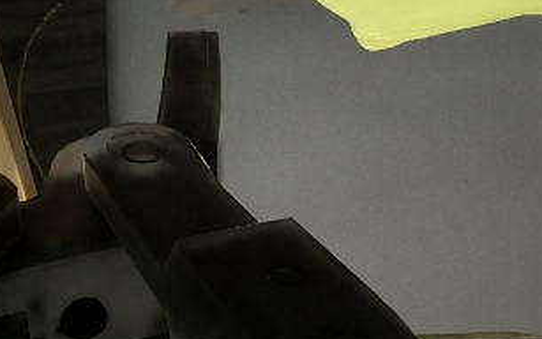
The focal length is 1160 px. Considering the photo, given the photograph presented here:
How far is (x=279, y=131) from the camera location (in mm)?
834

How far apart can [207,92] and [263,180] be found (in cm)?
70.4

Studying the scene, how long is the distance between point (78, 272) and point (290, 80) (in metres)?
0.710

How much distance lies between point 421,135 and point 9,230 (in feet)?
2.455

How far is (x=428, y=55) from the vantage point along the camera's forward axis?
83.0cm

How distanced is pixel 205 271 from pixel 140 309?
0.105ft

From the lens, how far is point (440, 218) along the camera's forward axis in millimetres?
875

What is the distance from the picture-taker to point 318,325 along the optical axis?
0.087 meters

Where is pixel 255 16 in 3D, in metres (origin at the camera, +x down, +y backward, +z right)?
(-0.106, -0.804, -0.011)

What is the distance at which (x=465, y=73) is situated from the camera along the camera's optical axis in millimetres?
836

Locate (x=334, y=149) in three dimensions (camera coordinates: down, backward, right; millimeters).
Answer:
(-15, -845, 46)

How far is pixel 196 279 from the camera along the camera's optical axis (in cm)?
9.3

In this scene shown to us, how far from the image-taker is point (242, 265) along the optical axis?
0.307ft

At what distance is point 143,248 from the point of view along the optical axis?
104 mm

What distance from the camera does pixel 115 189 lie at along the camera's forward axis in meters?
0.110

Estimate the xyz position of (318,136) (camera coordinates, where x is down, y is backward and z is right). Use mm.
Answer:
(-24, -840, 34)
